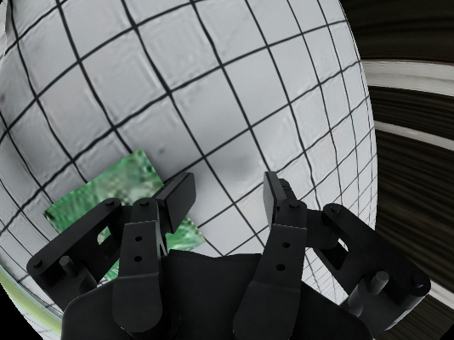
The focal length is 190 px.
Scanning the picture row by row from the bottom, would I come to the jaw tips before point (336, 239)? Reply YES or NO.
NO
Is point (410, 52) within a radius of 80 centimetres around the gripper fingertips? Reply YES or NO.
YES
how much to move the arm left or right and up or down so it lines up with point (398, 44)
right by 30.7 centimetres, up by 17.5 centimetres
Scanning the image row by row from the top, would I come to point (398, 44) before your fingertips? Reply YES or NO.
YES
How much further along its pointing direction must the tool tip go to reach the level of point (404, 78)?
17.7 centimetres
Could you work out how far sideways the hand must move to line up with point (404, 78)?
right by 32.4 centimetres
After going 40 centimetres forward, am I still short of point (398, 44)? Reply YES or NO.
NO
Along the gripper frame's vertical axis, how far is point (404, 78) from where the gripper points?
up by 11.0 centimetres
